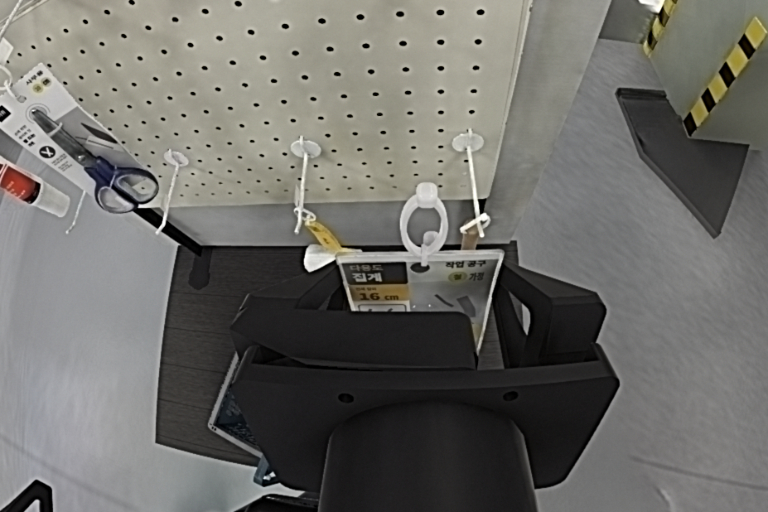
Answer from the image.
how far do I still have to push forward to be even with the blue scissors located at (84, 160) -> 10 centimetres from the fingertips.
Please report the left/right offset of the blue scissors located at (84, 160) from the gripper. -> Estimate: 29 centimetres to the left.
Up or down in my own frame, to aim at the blue scissors located at (84, 160)? -> Nudge it up.
